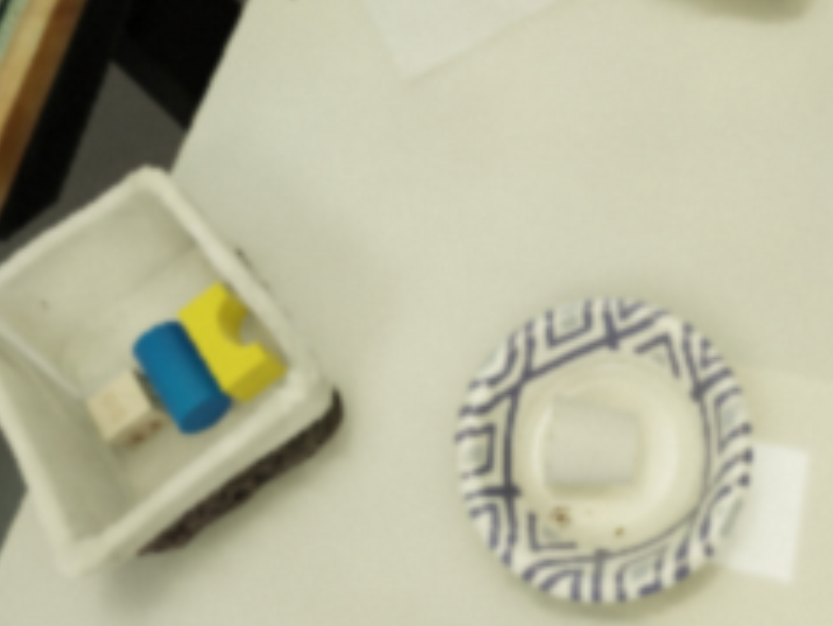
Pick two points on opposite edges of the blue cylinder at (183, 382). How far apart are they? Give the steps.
True span ≈ 6.7 cm
Opposite edges: (150, 329), (212, 426)
Span in the image = √((212 − 150)² + (426 − 329)²) = 115 px
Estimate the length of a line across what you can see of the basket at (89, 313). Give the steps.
True span ≈ 18.6 cm
Opposite edges: (35, 239), (223, 516)
Span in the image = √((223 − 35)² + (516 − 239)²) = 335 px
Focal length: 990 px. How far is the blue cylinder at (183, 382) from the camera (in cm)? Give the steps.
Distance from the camera = focal length × true span / span in the image = 990 × 6.7 / 115 = 57.7 cm
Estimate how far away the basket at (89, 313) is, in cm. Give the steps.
Distance from the camera = focal length × true span / span in the image = 990 × 18.6 / 335 = 55.0 cm
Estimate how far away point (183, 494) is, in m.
0.475
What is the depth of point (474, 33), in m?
0.673
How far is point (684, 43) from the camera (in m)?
0.642
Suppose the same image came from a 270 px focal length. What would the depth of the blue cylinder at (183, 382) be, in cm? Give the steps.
Distance from the camera = focal length × true span / span in the image = 270 × 6.7 / 115 = 15.7 cm
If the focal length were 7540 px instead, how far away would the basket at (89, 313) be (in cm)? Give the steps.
Distance from the camera = focal length × true span / span in the image = 7540 × 18.6 / 335 = 418.6 cm
